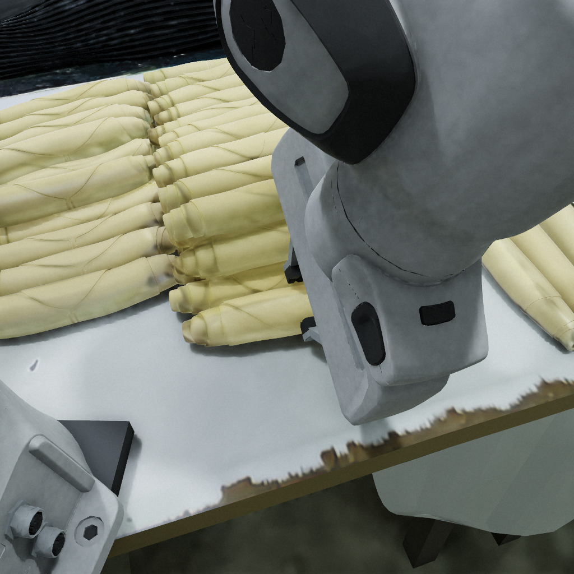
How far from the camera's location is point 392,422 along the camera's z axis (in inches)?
14.46

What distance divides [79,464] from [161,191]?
0.222 metres

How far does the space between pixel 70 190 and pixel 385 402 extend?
0.354 m

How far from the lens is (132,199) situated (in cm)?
50.6

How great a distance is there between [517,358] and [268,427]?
0.193 metres

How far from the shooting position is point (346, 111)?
0.642 ft

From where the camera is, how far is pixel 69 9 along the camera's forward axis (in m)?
0.747

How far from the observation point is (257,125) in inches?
19.93

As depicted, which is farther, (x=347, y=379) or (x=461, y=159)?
(x=347, y=379)

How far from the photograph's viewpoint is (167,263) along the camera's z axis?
0.451 meters

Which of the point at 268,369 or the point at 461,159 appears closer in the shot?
the point at 461,159

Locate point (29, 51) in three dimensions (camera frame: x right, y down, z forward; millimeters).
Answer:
(-354, -324, 734)

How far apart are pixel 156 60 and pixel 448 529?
0.919 m

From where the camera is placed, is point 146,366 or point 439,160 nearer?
point 439,160

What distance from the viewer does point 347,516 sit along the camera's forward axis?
1.166 metres

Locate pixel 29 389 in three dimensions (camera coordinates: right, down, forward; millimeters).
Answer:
(-192, 77, 397)

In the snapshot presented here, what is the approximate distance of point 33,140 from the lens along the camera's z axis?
0.521 metres

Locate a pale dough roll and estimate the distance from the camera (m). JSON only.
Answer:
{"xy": [57, 188], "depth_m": 0.486}
